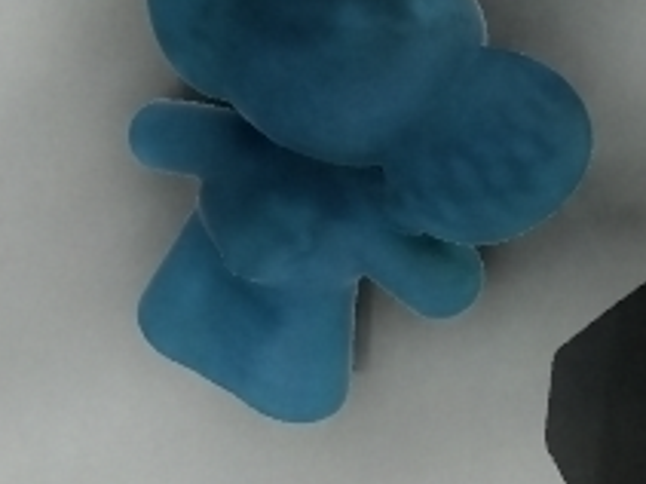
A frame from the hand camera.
- How far into the scene is the blue toy at [310, 114], counting from the camera?
- 13.7 cm
- Farther one, the spot at pixel [19, 231] or the spot at pixel [179, 274]?
- The spot at pixel [19, 231]
- How far is the spot at pixel [277, 467] from me, looking through this camera?
- 20.0 cm
- Depth check: which is nearer the camera, the spot at pixel [442, 145] or the spot at pixel [176, 93]?
- The spot at pixel [442, 145]
- Say the depth of the spot at pixel [641, 133].
- 15.8 cm
- Could you estimate how far the spot at pixel [598, 353] is from the camera?
- 8.7 cm
- Work out how far the spot at pixel [641, 133] is from the blue toy at [310, 114].
- 6.1 cm
